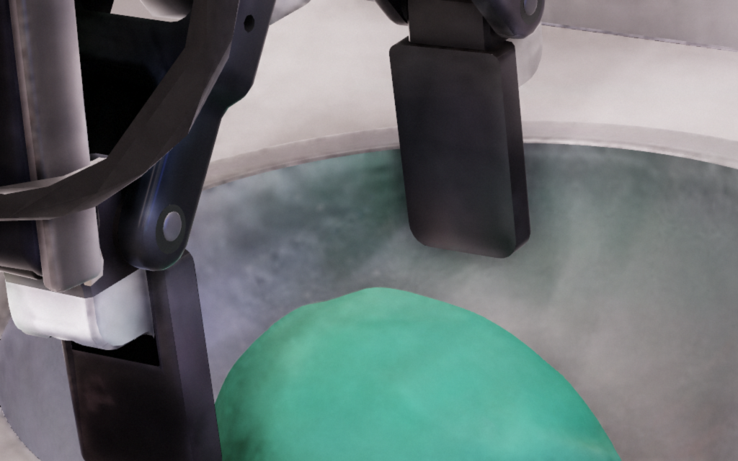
point (379, 48) z-depth ... 51.0 centimeters.
spatial distance point (49, 150) to point (618, 215) ... 15.7 centimeters.
distance from camera to point (432, 3) ... 42.3 centimeters.
additional distance point (236, 331) beyond point (49, 150) ... 13.1 centimeters.
